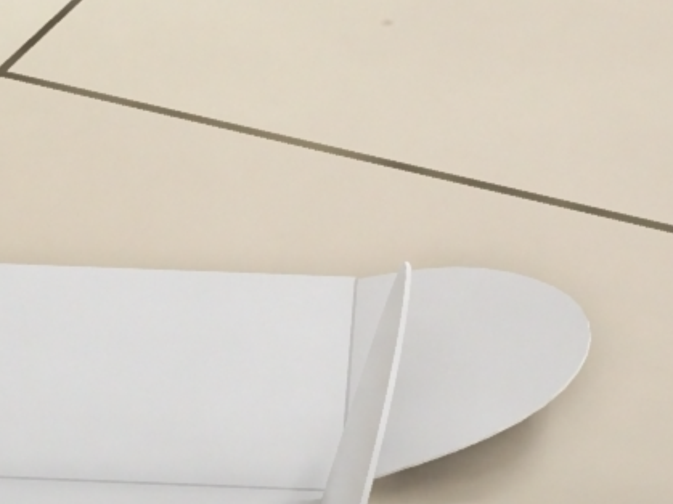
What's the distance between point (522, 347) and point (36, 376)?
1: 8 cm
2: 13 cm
2
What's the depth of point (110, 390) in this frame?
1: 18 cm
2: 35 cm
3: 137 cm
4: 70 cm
2
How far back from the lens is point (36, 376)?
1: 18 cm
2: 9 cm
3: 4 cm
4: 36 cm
4
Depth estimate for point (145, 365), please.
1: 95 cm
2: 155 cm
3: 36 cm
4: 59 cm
3
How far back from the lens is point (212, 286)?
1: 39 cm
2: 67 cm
1
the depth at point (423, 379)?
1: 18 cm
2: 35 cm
2
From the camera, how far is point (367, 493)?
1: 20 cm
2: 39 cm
1
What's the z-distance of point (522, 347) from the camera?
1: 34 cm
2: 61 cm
1
